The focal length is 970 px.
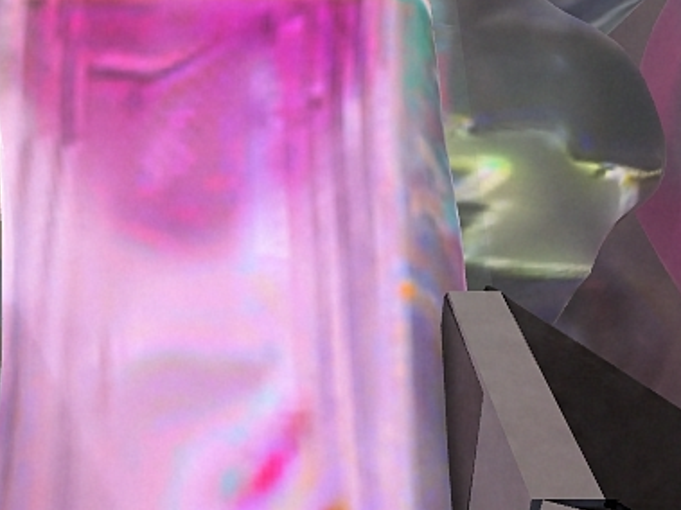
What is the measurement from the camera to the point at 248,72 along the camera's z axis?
0.128 meters

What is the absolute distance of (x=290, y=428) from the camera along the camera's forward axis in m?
0.110

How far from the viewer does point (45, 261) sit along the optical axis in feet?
0.380

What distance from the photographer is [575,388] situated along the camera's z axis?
96 mm

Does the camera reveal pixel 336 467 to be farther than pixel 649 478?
Yes

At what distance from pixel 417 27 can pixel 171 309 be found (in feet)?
0.163

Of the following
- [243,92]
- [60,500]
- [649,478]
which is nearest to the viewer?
[649,478]

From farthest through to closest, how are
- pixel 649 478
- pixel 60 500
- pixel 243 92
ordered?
pixel 243 92 → pixel 60 500 → pixel 649 478

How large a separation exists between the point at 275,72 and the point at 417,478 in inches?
2.17

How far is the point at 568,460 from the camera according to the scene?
0.279 ft

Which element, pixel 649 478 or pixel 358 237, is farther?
pixel 358 237

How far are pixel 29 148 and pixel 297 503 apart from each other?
57 mm

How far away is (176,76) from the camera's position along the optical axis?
12.8 centimetres

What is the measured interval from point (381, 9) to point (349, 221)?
3.1cm

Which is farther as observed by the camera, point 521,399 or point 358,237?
point 358,237

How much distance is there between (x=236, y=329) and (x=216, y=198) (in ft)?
0.058

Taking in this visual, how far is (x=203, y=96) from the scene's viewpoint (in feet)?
0.415

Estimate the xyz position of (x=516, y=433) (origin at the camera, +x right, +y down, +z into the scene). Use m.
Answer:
(0.016, 0.016, 0.088)

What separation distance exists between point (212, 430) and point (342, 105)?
0.045m

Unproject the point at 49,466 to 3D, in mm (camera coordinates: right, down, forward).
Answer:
(-33, 24, 106)

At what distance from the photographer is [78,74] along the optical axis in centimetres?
12.8

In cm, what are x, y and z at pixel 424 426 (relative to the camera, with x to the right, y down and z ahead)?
(0.9, 1.9, 11.0)

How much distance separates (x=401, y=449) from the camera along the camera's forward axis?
0.109m
